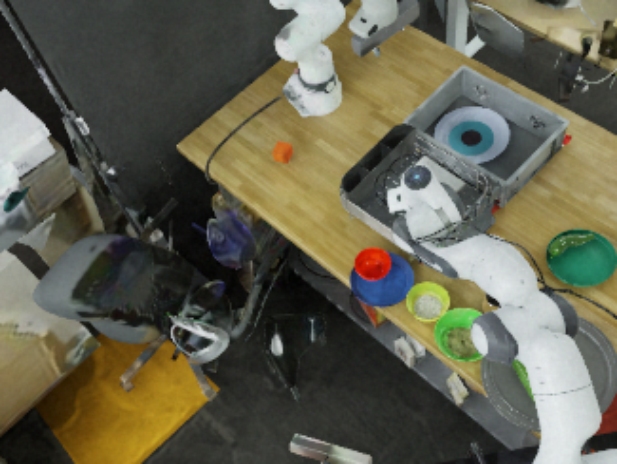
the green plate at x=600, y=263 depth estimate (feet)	7.2
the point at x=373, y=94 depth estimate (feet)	8.6
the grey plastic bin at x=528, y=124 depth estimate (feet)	8.0
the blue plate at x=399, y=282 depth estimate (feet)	7.3
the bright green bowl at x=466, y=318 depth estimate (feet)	7.0
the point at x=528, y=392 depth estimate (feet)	6.6
